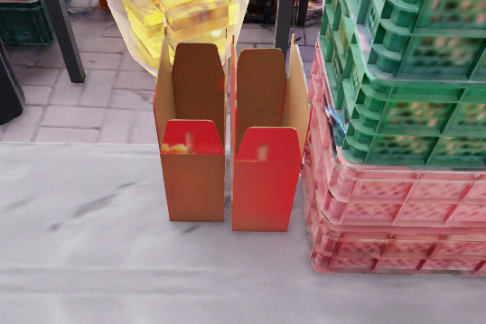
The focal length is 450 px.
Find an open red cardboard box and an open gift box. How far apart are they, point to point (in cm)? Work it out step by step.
Open red cardboard box: at (275, 170), depth ~ 96.0 cm
Open gift box: at (193, 199), depth ~ 108.3 cm
Difference in the image plane ~ 19.6 cm
Depth difference = 108.3 - 96.0 = 12.3 cm
Distance = sqrt(difference in the image plane**2 + depth difference**2) = sqrt(19.6**2 + 12.3**2) = 23.1 cm
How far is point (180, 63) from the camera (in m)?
1.093
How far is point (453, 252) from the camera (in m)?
1.005
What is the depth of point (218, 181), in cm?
103.2
